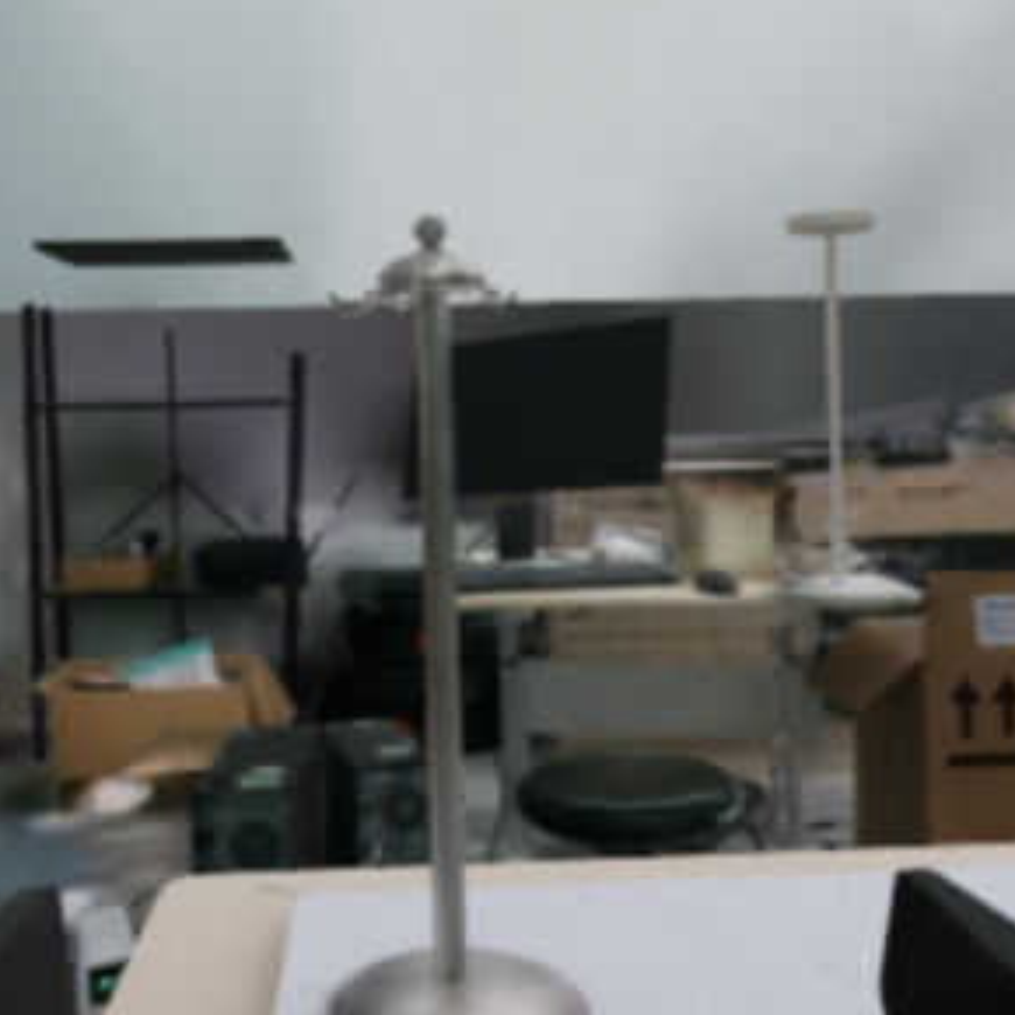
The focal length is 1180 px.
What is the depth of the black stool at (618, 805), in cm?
158.4
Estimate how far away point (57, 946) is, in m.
0.10
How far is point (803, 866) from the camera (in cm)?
88.2
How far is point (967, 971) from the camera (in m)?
0.09
